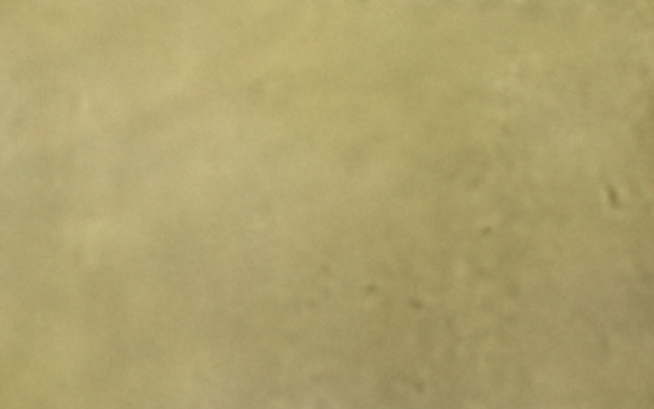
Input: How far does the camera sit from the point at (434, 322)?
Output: 0.224 meters.
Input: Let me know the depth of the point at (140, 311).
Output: 0.230 meters.
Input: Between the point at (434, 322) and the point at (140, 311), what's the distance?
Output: 0.052 meters.
